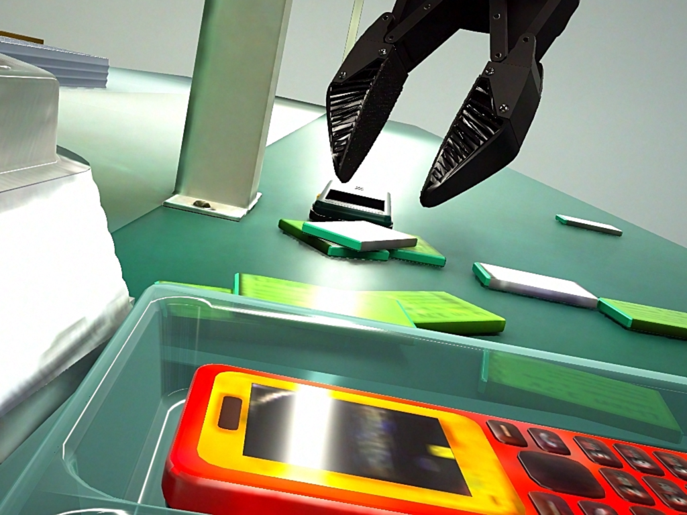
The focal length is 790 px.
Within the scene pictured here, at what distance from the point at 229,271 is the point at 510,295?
141 mm

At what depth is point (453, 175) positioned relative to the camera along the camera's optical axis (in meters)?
0.377

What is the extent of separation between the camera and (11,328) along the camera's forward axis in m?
0.135

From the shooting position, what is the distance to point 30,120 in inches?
6.37

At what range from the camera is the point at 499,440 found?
0.512ft

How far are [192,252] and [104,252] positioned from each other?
0.144 m

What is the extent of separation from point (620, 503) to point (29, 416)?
0.107 meters

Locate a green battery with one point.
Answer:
(615,310)

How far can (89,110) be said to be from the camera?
880 millimetres

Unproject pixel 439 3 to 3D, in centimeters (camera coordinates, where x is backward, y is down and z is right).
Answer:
(-42.2, -13.6, 5.1)

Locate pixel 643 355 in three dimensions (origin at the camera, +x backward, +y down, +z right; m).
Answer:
(-0.312, 0.039, 0.119)

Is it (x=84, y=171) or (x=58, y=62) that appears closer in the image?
(x=84, y=171)

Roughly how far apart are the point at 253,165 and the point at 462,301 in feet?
0.565

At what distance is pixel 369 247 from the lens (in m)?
0.370

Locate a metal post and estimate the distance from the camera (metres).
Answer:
[213, 151], 0.434 metres

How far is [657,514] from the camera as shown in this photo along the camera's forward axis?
0.454ft

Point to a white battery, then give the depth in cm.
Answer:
(374, 240), 37.4 cm

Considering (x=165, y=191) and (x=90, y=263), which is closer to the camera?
(x=90, y=263)

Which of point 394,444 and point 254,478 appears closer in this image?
point 254,478

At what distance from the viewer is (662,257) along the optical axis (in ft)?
2.158
